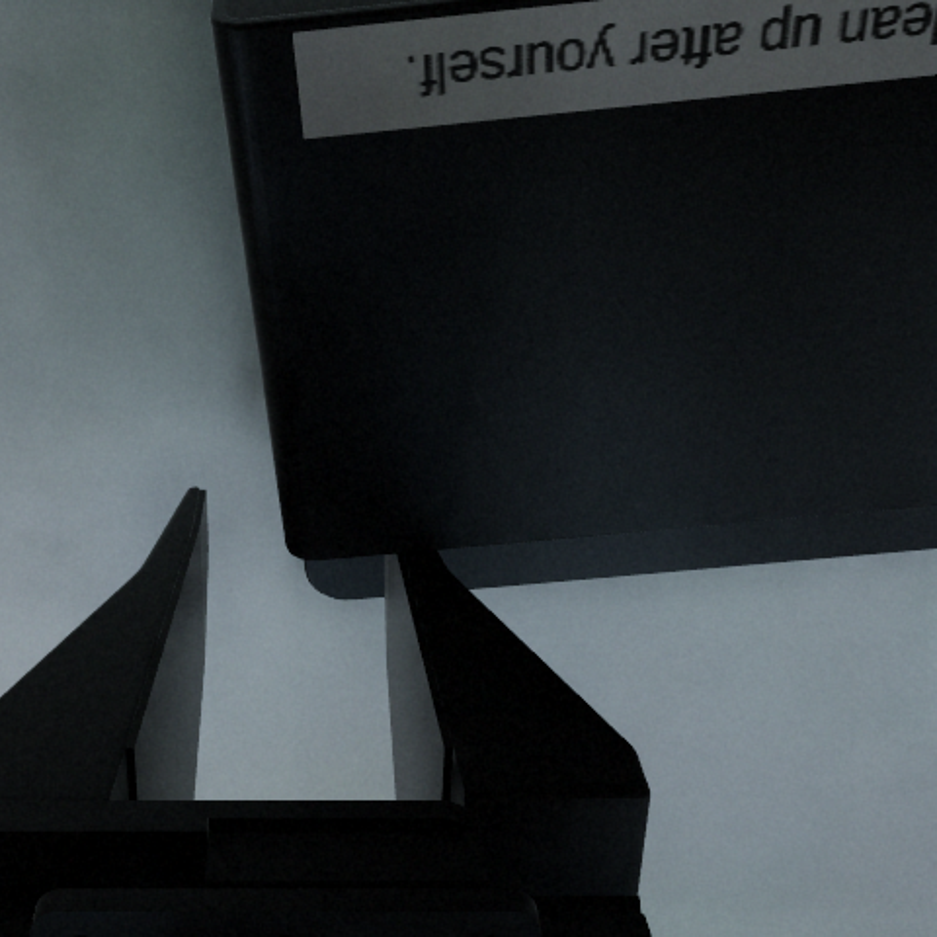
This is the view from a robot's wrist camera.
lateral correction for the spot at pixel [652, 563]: right
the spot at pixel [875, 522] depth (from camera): 24.1 cm
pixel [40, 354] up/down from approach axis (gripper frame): 2.5 cm up
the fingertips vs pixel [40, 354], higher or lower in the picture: lower
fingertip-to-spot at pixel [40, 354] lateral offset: 4.1 cm left
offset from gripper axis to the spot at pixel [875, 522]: 10.3 cm right, 0.9 cm down
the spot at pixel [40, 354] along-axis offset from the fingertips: 1.0 cm
